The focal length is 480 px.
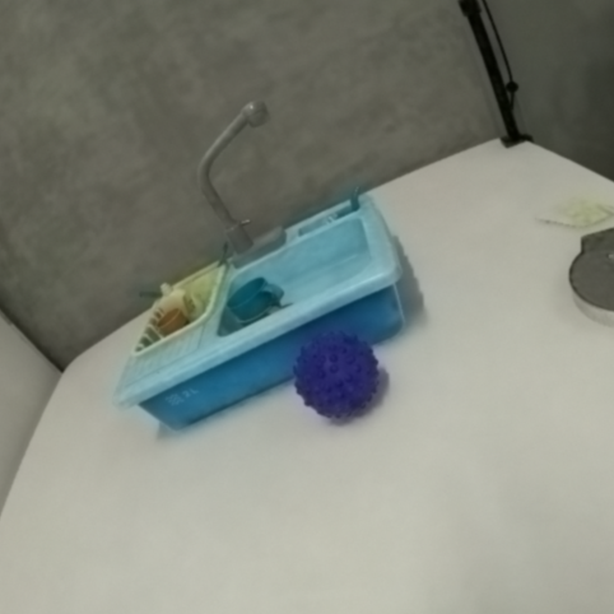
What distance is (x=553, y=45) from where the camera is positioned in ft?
3.035

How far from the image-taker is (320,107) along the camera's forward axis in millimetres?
904

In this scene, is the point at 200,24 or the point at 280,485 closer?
the point at 280,485

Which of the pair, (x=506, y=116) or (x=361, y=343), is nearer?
(x=361, y=343)

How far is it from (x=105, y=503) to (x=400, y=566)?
44.4cm

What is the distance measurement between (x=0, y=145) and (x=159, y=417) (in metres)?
0.762

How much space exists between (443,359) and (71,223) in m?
0.880

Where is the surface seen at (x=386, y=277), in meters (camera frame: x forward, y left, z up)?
(0.472, -0.079, 0.031)

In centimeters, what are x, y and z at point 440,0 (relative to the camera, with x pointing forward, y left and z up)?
(79.3, -23.1, 62.0)

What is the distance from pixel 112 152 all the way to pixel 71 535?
0.728 metres

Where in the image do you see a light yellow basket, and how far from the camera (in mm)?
(205, 283), 726 mm

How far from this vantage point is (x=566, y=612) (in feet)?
0.731

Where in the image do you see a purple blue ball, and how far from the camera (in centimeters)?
[335, 362], 43.4 centimeters

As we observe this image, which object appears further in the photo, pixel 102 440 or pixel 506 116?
pixel 506 116

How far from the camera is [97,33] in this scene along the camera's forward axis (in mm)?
793

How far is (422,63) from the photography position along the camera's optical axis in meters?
0.860

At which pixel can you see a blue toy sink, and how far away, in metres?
(331, 274), 0.659 metres

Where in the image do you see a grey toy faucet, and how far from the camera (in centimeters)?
(235, 236), 67.0 centimeters

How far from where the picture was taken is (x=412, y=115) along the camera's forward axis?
91.5 cm

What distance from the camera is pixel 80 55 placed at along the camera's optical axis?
31.91 inches

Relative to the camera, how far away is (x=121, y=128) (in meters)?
0.896
